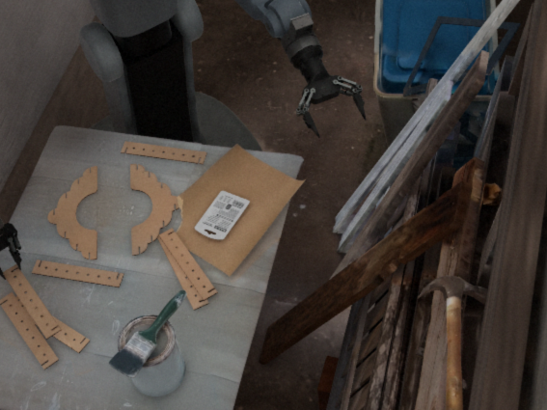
3D distance between the green handled paint brush seen at (127,356) and the holed strip seen at (28,338)	0.31 metres
3D distance between the point at (39,51) and the large tan paper sheet seen at (241,238)	1.02 metres
3D distance between the point at (163,132) and the point at (502,238)	1.19 metres
3D distance between the point at (143,57) and the point at (187,268)	0.54 metres
